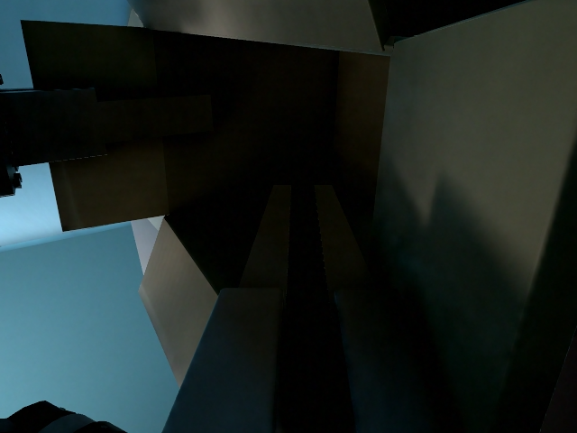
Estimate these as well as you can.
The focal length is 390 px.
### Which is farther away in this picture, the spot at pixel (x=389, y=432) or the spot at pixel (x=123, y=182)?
spot at pixel (x=123, y=182)

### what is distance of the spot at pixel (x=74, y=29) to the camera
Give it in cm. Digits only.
15.0

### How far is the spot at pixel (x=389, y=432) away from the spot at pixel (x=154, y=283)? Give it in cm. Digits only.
17.9

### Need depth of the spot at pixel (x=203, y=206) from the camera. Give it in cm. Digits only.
20.1

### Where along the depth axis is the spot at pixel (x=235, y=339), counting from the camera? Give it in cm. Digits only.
3.1

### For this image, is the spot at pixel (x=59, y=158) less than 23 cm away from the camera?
Yep.

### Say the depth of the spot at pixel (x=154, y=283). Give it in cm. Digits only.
18.7

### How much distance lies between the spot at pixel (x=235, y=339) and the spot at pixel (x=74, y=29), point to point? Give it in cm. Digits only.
16.3

